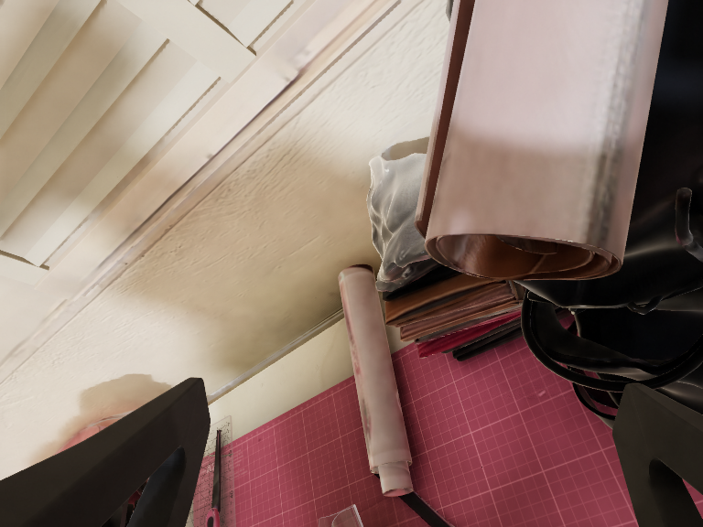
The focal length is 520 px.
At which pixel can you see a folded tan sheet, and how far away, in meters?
(403,306), 0.434 meters

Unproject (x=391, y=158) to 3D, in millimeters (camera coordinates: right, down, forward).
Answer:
(39, -102, 506)

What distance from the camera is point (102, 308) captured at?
0.609 m

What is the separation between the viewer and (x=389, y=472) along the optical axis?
0.471 meters

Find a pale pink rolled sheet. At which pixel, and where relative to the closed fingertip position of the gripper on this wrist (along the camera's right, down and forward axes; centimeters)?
(382, 455), offset (1.7, 14.6, 36.7)

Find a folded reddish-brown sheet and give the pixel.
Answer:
(508,290)

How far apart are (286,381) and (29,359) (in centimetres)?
33.0

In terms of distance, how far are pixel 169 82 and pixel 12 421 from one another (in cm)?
65.7

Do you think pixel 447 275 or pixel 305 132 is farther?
pixel 305 132

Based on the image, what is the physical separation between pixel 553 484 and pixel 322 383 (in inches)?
11.17

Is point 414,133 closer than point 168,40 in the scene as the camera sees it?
No

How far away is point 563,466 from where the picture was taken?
0.411 metres

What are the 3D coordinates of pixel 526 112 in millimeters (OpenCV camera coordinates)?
(57, -49, 169)

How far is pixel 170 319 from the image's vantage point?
653mm

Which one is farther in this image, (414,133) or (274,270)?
(274,270)

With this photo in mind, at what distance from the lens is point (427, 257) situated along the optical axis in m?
0.360

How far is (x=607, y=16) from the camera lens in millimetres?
172

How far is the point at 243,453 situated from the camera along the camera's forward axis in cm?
65.8

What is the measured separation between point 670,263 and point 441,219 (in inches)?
4.94

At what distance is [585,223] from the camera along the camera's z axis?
6.24 inches
